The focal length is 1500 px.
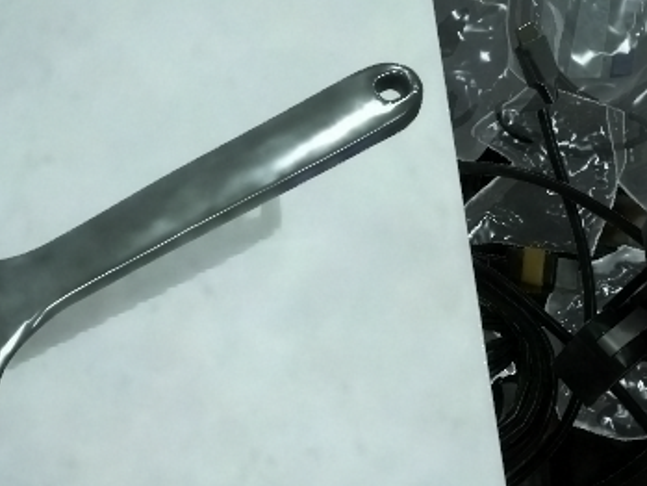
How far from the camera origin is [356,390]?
2.003ft

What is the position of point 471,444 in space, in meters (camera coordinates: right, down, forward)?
(0.059, 0.081, 0.608)

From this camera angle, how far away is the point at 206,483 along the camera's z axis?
0.588 m

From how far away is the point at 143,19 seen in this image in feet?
2.182

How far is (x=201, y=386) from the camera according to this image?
60.3 centimetres

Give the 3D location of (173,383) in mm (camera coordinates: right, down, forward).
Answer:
(-61, 56, 602)

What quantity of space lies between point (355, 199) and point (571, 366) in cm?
14.6

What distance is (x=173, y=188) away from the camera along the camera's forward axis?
0.510 metres

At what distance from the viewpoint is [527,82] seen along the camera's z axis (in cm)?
79.7

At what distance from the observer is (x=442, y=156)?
65.7 centimetres

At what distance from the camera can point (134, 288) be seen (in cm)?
61.5

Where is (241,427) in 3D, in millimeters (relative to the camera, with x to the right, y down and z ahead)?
(-33, 74, 598)

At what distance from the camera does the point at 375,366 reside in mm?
616
